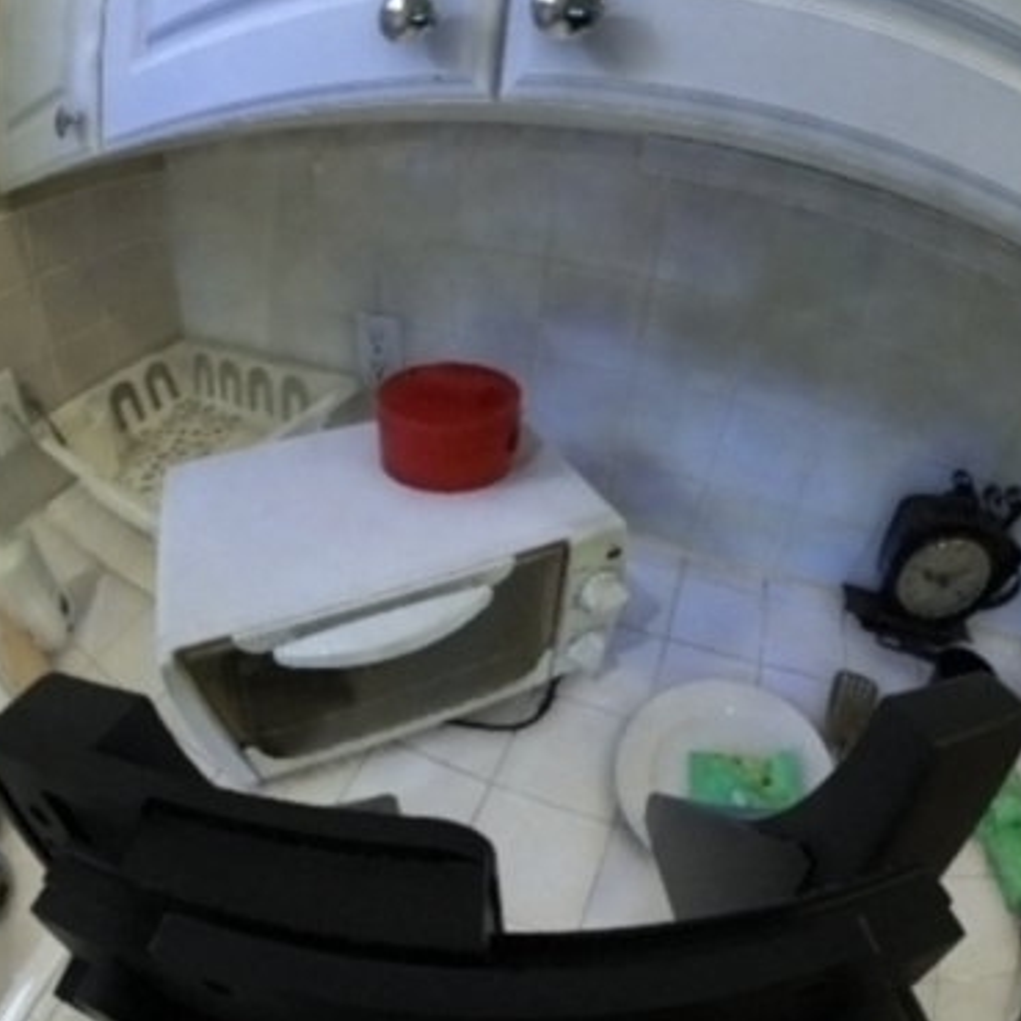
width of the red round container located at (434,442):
0.108 meters
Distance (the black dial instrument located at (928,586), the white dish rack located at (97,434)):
1.116 meters
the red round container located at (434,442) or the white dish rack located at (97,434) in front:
the red round container
